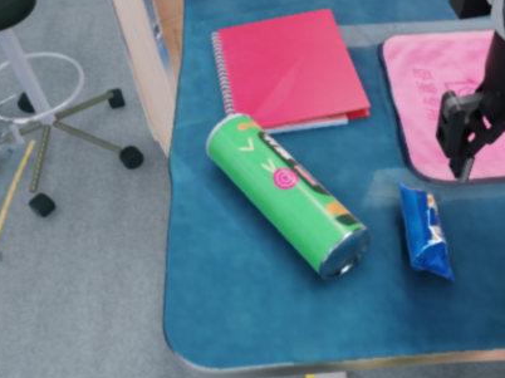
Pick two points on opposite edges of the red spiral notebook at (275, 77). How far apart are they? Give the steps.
Real size ≈ 18.2 cm
Edge pixels: (221, 88), (352, 62)
Size in pixels = √((352 - 221)² + (88 - 62)²) = 134 px
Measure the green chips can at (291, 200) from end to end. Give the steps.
Real size ≈ 21.2 cm
Edge pixels: (219, 128), (354, 263)
Size in pixels = √((354 - 219)² + (263 - 128)²) = 191 px
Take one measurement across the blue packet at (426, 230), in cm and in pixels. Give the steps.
Real size ≈ 3.7 cm
Edge pixels: (405, 235), (442, 227)
Size in pixels = √((442 - 405)² + (235 - 227)²) = 38 px
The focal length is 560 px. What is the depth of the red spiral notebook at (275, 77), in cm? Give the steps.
Distance from the camera = focal length · real size / size in pixels = 560 · 18.2 / 134 = 76.1 cm
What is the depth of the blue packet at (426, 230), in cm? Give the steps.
Distance from the camera = focal length · real size / size in pixels = 560 · 3.7 / 38 = 54.5 cm
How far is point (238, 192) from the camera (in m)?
0.656
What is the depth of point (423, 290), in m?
0.578
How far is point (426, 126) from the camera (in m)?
0.714
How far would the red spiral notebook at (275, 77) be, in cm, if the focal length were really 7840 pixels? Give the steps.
Distance from the camera = focal length · real size / size in pixels = 7840 · 18.2 / 134 = 1064.8 cm
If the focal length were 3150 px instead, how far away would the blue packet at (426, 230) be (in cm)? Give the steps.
Distance from the camera = focal length · real size / size in pixels = 3150 · 3.7 / 38 = 306.7 cm
